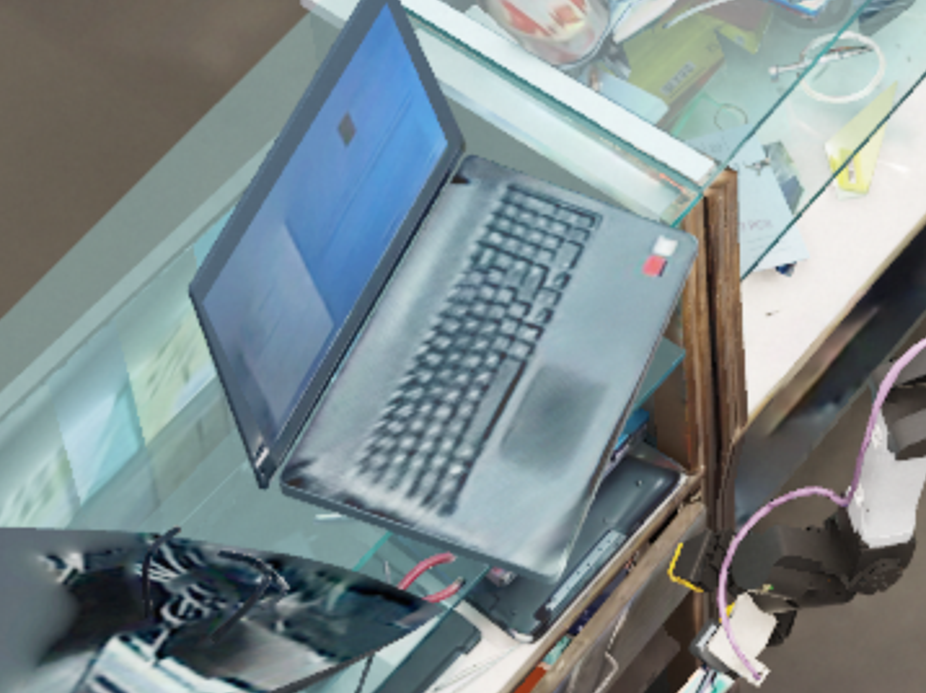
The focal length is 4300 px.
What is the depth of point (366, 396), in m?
3.874
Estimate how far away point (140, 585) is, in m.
3.758
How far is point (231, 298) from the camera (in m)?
3.705
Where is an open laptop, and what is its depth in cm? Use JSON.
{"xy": [456, 409], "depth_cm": 386.2}
